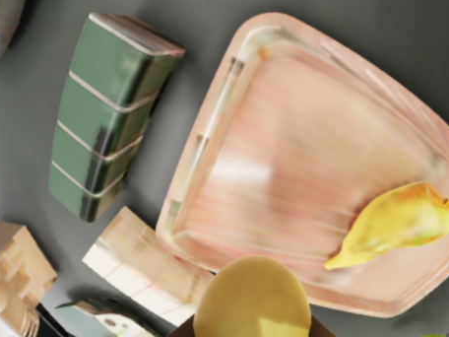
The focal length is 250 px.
(1) Would the tool's pointing direction hit within 3 cm of the yellow produce seen at column 395, row 221?
Solution: No.
(2) What move in the gripper's own frame would carry the fingertips to the dark green striped block seen at column 98, row 155?
Solution: Shift 6 cm left, 6 cm up and 2 cm forward.
